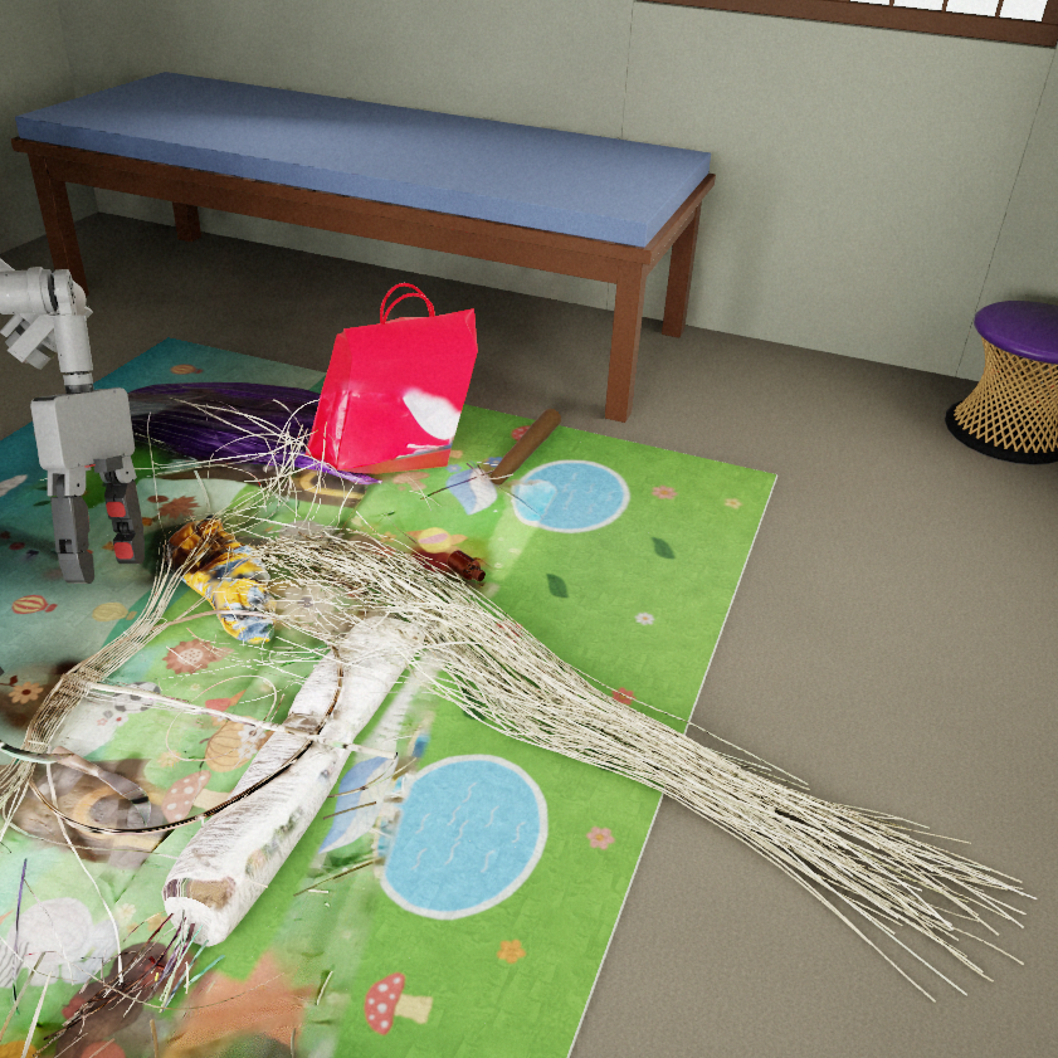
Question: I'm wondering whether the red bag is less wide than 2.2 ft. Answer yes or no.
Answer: yes

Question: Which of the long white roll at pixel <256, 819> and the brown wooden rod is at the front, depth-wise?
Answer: long white roll

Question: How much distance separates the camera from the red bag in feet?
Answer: 8

